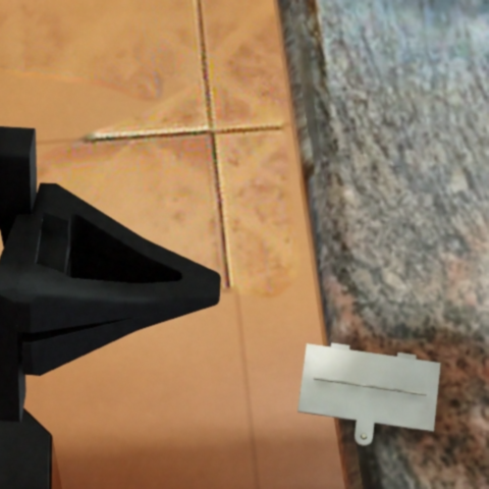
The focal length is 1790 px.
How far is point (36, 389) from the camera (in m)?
1.700
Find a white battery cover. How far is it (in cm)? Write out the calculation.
Location: (330, 374)
Edge pixels: (300, 388), (435, 406)
Span in the image = sqrt((435 - 300)**2 + (406 - 388)**2) = 136 px
True span ~ 5.7 cm
Depth = focal length * true span / span in the image = 1790 * 5.7 / 136 = 75.0 cm
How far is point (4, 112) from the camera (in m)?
1.828
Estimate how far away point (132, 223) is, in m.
1.769
